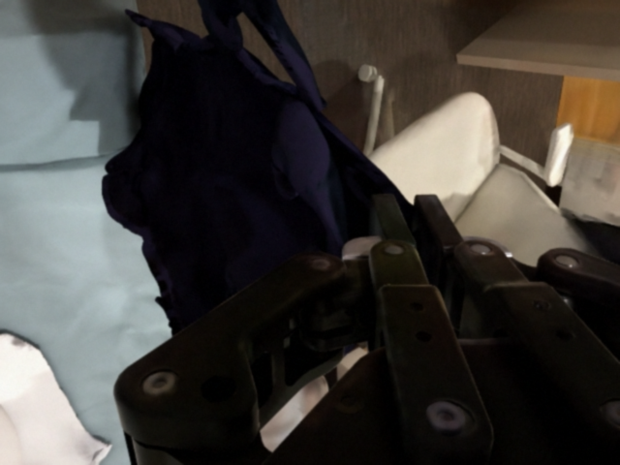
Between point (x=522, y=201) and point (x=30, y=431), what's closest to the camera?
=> Point (x=30, y=431).
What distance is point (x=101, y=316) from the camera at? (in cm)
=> ~66.2 cm.
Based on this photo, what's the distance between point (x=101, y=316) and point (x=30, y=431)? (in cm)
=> ~15.8 cm.
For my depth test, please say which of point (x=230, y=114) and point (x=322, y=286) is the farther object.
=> Point (x=230, y=114).
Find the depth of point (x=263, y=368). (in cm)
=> ~10.8 cm.
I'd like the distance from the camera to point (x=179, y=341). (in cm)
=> ~9.4 cm.
